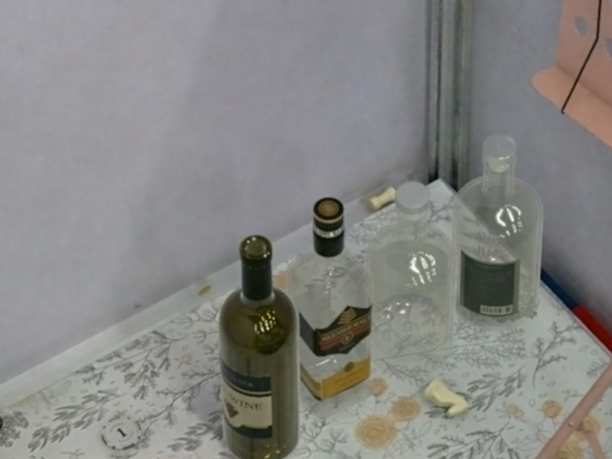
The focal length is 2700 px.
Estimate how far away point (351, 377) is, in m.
2.620
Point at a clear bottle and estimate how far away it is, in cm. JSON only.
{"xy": [401, 291], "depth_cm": 257.9}
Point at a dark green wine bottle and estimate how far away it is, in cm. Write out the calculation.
Location: (272, 402)
Endpoints: (218, 350), (299, 349)
Apparent size = √((299 - 218)² + (350 - 349)²) = 81 px
True size ≈ 7.5 cm
Depth = focal length × true size / apparent size = 2700 × 7.5 / 81 = 250.0 cm
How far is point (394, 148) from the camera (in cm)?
283.9
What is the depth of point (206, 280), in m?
2.785
